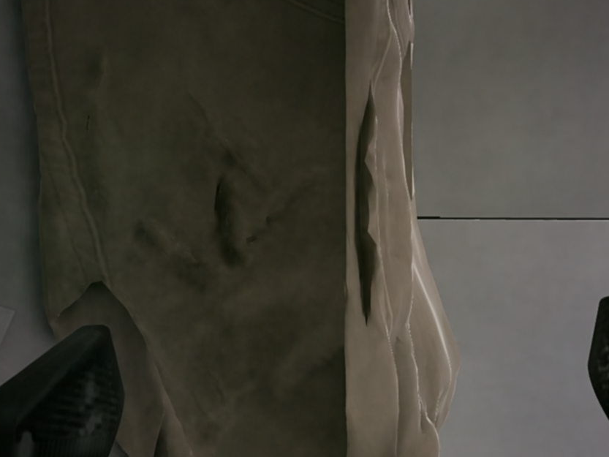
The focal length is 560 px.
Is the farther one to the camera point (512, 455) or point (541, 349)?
point (512, 455)

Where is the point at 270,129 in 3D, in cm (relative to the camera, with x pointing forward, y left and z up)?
(21.2, 1.3, 3.8)

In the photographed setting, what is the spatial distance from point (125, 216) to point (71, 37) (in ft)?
0.211

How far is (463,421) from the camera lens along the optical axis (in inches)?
19.47

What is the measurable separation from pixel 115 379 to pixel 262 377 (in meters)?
0.110

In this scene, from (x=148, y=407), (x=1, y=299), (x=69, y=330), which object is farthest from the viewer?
(x=148, y=407)

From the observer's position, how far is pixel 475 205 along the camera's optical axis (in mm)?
444

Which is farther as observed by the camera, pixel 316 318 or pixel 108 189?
pixel 316 318

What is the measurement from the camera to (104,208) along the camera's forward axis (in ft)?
0.674

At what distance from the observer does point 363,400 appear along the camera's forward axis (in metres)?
0.116

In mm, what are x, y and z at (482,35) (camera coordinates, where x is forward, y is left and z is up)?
(417, -135, 146)

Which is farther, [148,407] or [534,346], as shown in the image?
[534,346]

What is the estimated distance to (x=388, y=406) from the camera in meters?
0.118

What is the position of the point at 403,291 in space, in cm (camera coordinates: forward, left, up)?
(12.9, -2.3, -1.5)

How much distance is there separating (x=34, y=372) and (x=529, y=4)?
0.417 meters

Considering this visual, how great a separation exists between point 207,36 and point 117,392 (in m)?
0.135

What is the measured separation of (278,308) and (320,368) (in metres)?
0.029

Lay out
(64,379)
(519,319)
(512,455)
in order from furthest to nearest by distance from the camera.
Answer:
(512,455) > (519,319) > (64,379)

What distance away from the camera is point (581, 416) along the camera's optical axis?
45.7 cm

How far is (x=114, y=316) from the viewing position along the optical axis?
239 mm

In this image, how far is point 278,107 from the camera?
21.1 cm

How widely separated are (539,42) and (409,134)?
24.8cm

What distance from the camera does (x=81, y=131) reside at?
20.3cm
